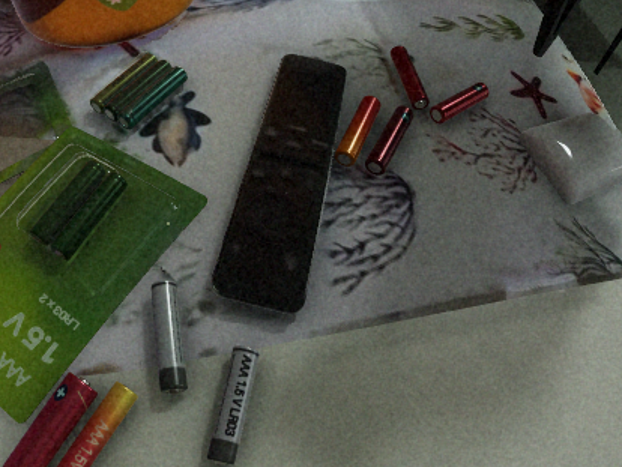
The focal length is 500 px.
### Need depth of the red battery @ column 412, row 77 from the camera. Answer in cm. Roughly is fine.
The z-distance from the camera to the red battery @ column 412, row 77 is 23cm.

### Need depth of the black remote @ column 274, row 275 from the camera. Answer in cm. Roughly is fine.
The z-distance from the camera to the black remote @ column 274, row 275 is 19cm.

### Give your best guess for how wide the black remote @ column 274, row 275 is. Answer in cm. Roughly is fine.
From the image, the width of the black remote @ column 274, row 275 is estimated at 4cm.

